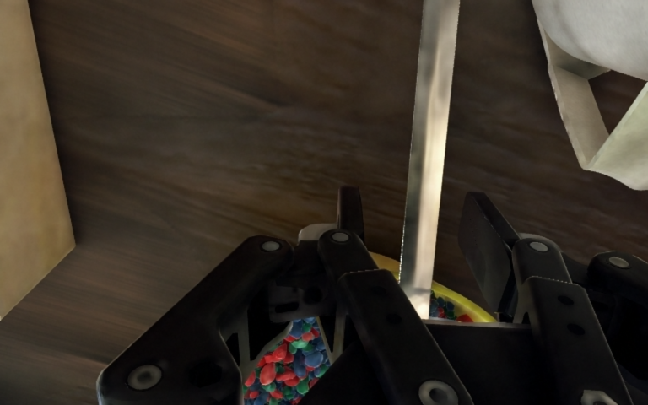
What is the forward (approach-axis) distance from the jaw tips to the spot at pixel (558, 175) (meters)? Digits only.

0.06

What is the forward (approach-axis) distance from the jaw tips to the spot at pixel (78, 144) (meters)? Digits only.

0.06

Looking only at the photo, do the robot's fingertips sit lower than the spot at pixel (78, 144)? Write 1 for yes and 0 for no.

1

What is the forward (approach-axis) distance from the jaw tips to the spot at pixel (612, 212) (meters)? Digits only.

0.06

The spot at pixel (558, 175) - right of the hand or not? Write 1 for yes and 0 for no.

1

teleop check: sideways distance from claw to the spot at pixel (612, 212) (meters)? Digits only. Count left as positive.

-0.12

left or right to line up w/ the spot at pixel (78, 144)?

left

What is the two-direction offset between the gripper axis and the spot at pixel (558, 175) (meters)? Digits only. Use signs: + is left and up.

[-0.08, -0.01]

